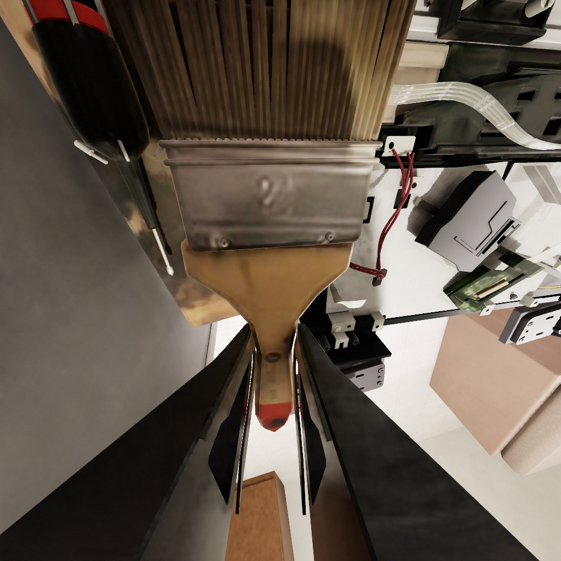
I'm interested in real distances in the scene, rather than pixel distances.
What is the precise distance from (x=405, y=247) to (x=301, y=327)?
12.2cm

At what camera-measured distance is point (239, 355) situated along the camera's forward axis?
0.069m

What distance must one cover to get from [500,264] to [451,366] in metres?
1.697

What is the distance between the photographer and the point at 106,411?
0.148 metres

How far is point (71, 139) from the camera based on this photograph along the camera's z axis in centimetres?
18.1

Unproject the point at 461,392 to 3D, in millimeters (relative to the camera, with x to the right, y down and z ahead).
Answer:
(1251, 774, 1389)

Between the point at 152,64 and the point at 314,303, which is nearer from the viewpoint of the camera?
the point at 152,64

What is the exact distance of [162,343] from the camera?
0.241m

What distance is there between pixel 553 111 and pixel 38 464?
0.359 m

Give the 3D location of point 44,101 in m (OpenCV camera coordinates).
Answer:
(-0.191, -0.144, 0.162)

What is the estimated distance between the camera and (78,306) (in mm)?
147

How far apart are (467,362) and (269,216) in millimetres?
1782

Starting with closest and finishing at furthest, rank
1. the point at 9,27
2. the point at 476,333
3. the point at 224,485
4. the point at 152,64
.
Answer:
the point at 152,64, the point at 224,485, the point at 9,27, the point at 476,333

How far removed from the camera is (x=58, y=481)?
0.110 m

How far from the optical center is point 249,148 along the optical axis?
0.054 metres

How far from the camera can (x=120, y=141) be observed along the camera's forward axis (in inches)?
4.97

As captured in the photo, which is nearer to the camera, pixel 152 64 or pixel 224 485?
pixel 152 64
